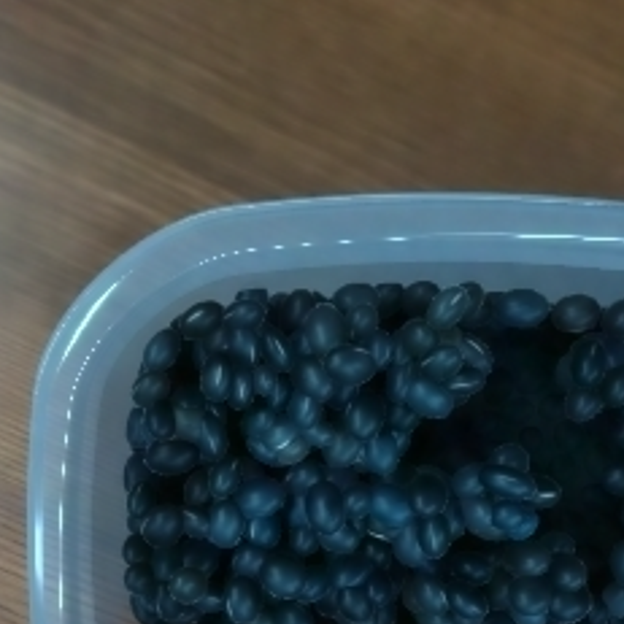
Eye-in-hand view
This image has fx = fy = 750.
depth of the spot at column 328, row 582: 16 cm
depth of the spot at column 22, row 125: 19 cm
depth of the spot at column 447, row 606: 16 cm
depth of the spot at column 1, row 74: 18 cm
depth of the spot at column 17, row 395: 19 cm
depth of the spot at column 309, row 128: 20 cm
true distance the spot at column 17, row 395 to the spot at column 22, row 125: 7 cm
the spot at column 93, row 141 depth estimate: 19 cm
